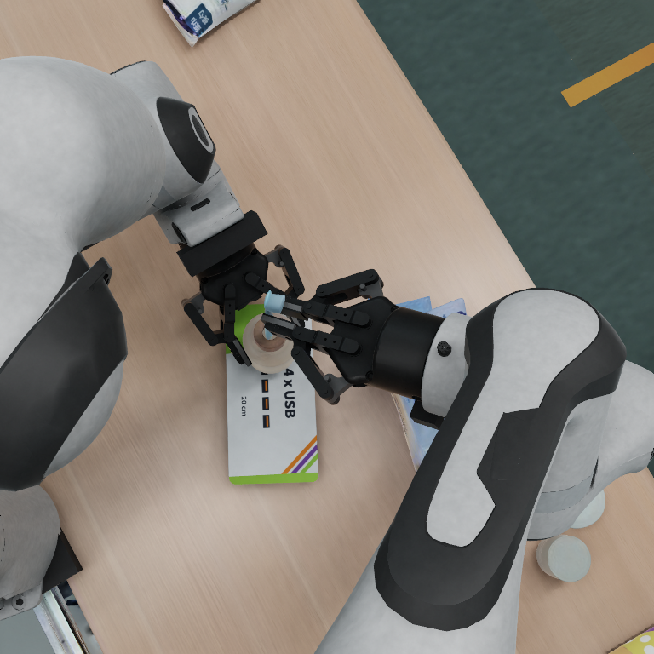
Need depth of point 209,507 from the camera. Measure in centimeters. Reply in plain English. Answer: The depth of point 209,507 is 92.8 cm.
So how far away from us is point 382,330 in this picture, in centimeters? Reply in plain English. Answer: The estimated depth of point 382,330 from the camera is 63.4 cm.
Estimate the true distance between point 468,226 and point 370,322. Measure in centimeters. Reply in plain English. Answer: The distance of point 468,226 from point 370,322 is about 41.0 cm.
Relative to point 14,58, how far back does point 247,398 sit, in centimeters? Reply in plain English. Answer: The depth of point 247,398 exceeds that of point 14,58 by 55.2 cm.
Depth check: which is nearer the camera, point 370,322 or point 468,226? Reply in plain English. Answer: In this photo, of point 370,322 and point 468,226, the one closer to the camera is point 370,322.
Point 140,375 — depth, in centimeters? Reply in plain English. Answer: The distance from the camera to point 140,375 is 95.4 cm.
